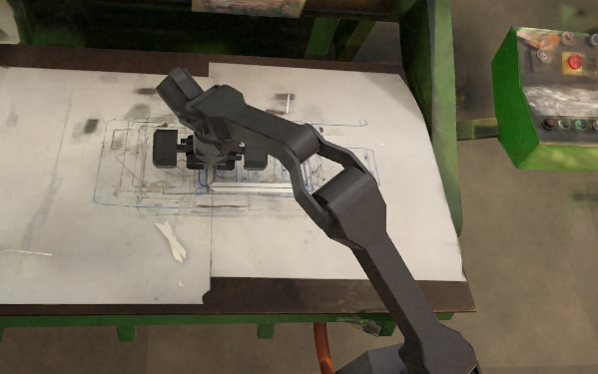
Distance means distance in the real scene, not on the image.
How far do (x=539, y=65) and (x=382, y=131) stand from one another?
14.36 inches

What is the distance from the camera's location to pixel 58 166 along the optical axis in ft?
3.714

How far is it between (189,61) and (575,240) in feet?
4.610

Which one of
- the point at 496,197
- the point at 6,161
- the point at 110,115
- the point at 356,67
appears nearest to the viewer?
the point at 6,161

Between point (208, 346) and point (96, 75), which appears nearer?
point (96, 75)

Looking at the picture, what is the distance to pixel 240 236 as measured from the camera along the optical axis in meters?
1.082

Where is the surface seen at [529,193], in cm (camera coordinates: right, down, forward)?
(75.3, 2.3, 214.8)

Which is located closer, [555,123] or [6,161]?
[6,161]

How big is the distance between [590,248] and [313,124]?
125.9cm

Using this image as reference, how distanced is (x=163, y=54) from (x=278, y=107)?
27.5 centimetres

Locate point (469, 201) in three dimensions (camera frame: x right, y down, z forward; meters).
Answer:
(0.546, 0.048, 2.103)

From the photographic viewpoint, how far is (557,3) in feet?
8.208

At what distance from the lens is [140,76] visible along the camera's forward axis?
51.59 inches

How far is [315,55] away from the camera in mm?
2239

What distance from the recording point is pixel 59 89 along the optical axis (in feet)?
4.124

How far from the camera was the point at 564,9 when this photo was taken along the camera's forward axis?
2.495 meters

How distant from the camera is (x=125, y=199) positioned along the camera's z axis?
43.38 inches
